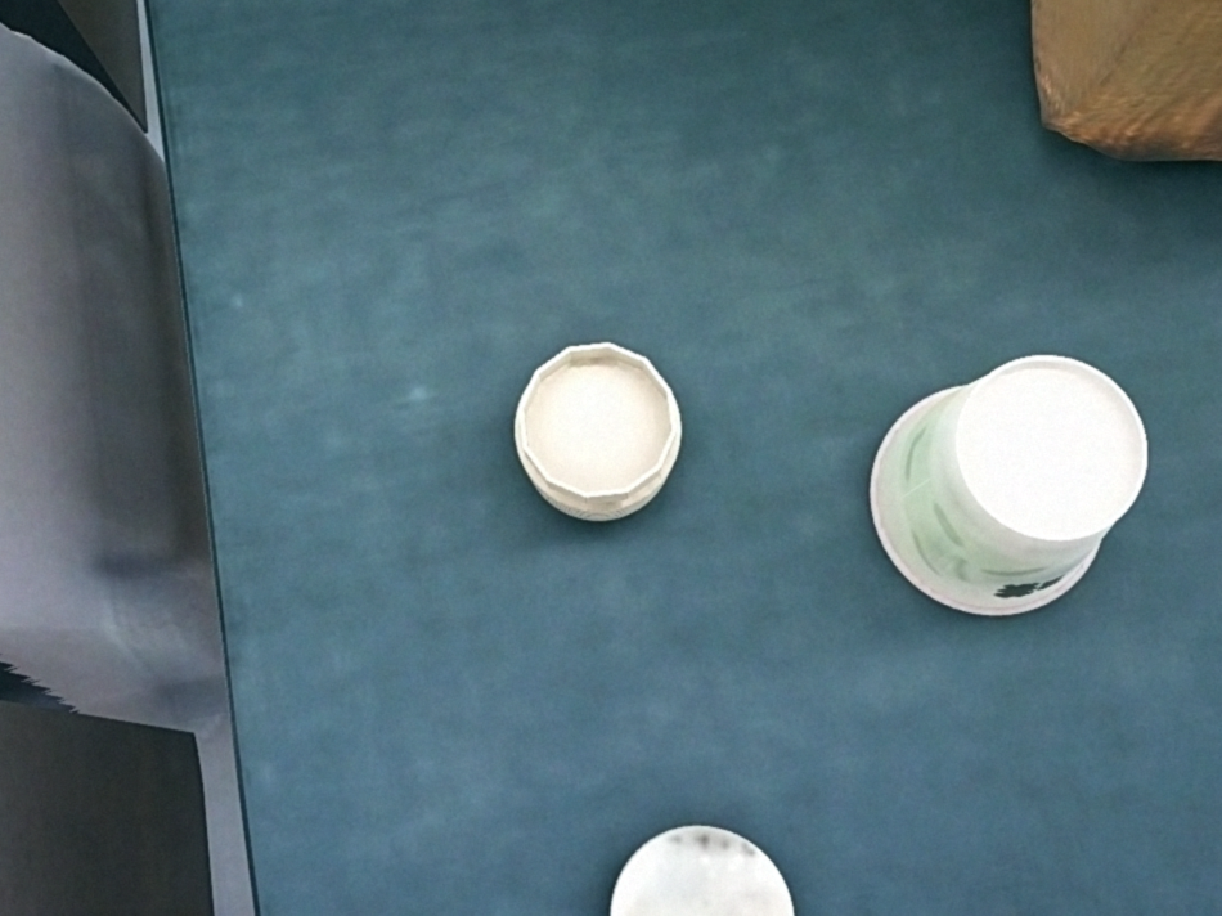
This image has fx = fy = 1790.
how wide would u say the white container located at 606,452 is
(in cm)
5.1
